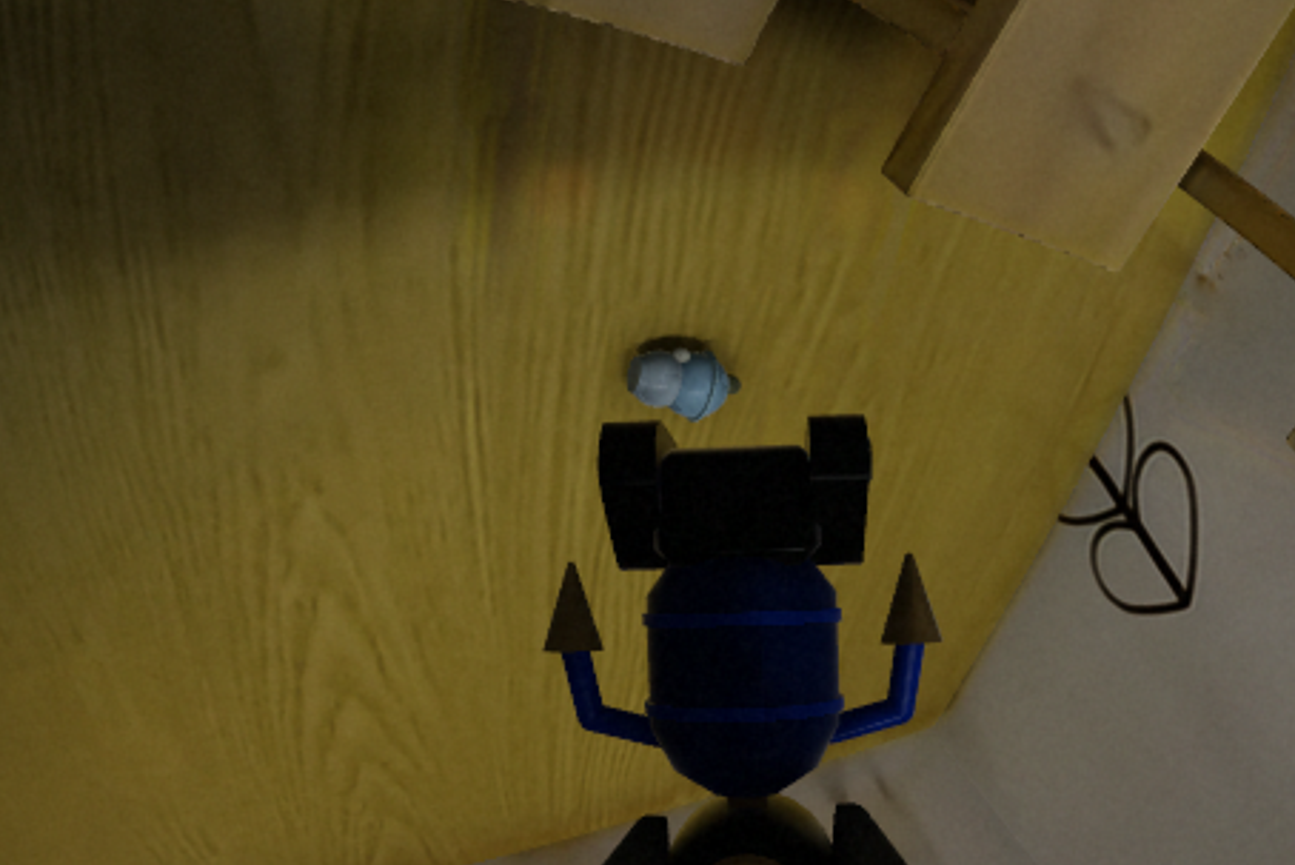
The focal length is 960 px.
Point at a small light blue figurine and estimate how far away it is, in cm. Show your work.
Location: (691, 398)
Edge pixels: (630, 360), (726, 396)
Size in pixels = √((726 - 630)² + (396 - 360)²) = 103 px
True size ≈ 3.1 cm
Distance = focal length × true size / size in pixels = 960 × 3.1 / 103 = 28.9 cm
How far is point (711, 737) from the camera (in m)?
0.10
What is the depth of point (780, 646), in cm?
9.6
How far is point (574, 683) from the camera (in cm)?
10.2
